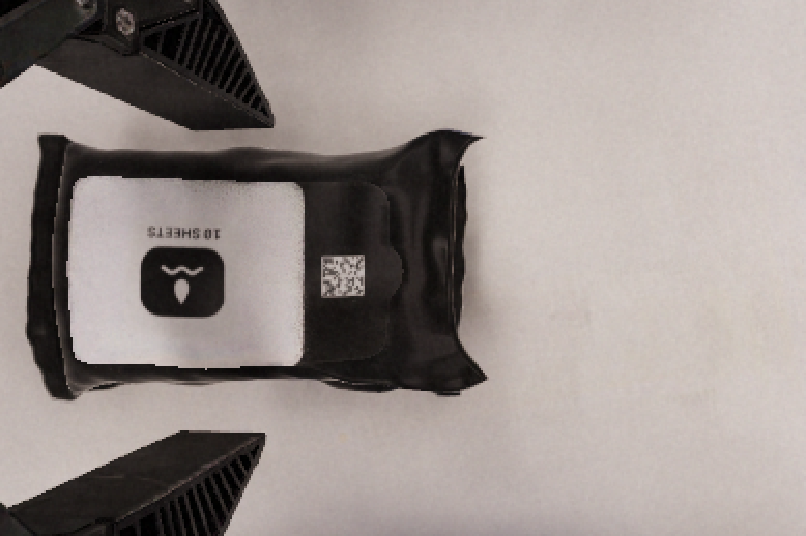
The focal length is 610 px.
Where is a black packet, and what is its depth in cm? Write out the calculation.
Position in the image: (347, 226)
Edges: (29, 268), (453, 263)
Apparent size = √((453 − 29)² + (268 − 263)²) = 424 px
Real size ≈ 12.9 cm
Distance = focal length × real size / apparent size = 610 × 12.9 / 424 = 18.6 cm
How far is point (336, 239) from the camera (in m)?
0.172
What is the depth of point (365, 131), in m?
0.240
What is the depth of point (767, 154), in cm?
27.0
